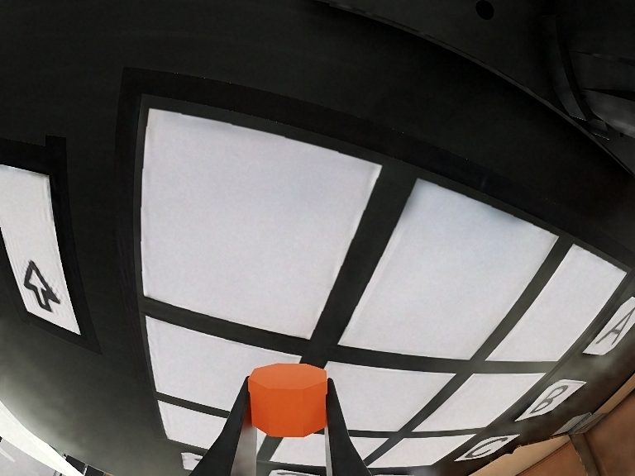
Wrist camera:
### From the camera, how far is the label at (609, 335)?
~168 mm.

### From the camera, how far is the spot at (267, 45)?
~85 mm.

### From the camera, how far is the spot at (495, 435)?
~245 mm.

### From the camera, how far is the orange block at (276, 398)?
~96 mm.

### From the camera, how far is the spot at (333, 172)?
~107 mm.

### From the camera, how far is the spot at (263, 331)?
~146 mm.

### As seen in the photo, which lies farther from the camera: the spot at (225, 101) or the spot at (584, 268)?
The spot at (584, 268).

